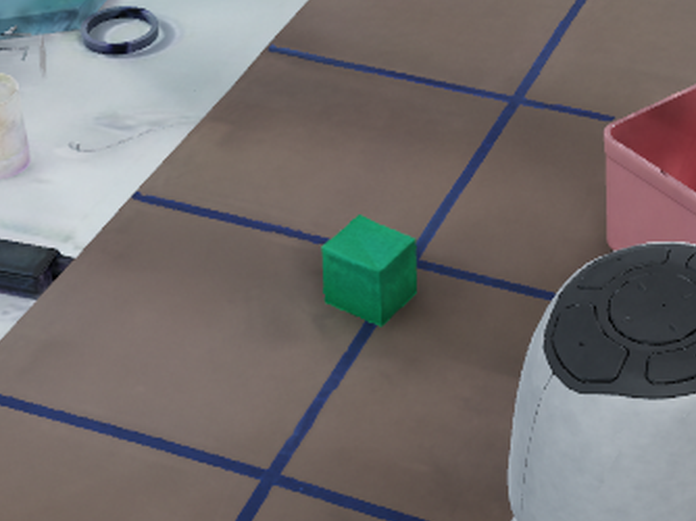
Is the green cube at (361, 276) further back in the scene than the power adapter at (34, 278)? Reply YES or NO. NO.
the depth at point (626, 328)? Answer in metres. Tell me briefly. 0.478m.
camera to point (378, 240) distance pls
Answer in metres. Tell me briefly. The camera is 1.086m from point (378, 240).
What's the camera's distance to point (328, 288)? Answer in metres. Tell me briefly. Its depth is about 1.098m.
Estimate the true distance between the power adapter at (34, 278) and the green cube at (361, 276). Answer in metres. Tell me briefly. They're about 0.308m apart.
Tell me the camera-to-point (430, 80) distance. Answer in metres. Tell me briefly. Somewhere near 1.336m.
